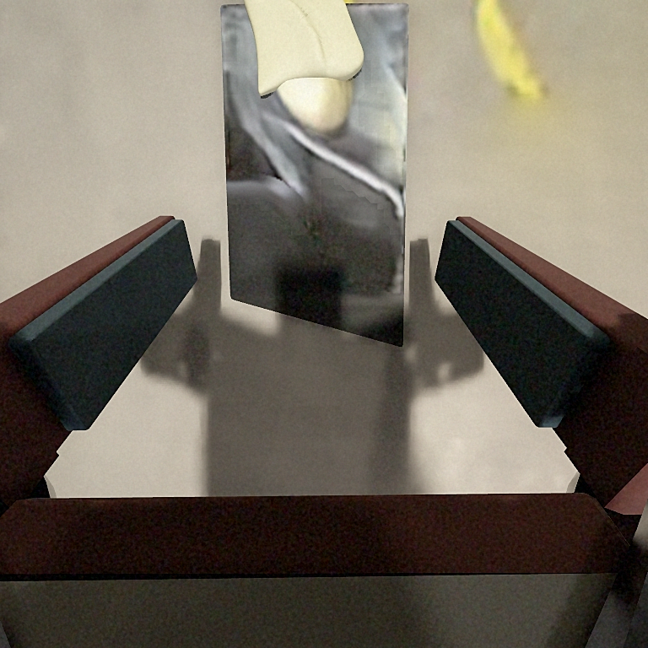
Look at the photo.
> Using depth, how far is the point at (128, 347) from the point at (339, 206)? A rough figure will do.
4 inches
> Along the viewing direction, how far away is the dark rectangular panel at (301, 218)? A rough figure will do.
5 inches
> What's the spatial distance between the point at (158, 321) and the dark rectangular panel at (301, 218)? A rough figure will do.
3 inches
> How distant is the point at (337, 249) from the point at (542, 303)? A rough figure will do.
3 inches
